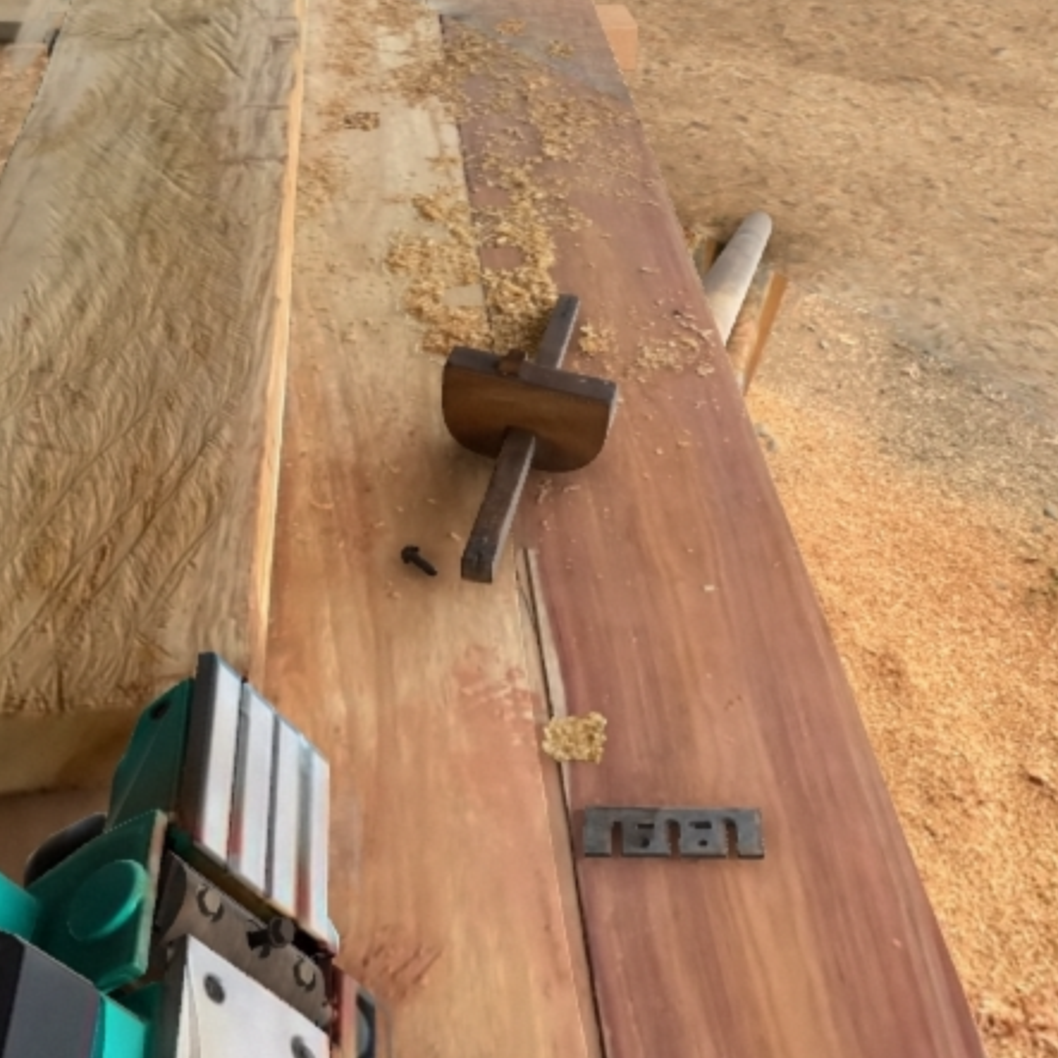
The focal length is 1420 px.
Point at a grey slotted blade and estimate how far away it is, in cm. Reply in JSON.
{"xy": [705, 844], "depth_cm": 64.9}
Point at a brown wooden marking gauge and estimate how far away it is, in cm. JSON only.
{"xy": [545, 404], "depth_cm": 81.3}
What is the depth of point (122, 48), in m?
1.066
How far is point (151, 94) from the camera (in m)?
1.018
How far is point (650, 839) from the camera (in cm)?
64.8
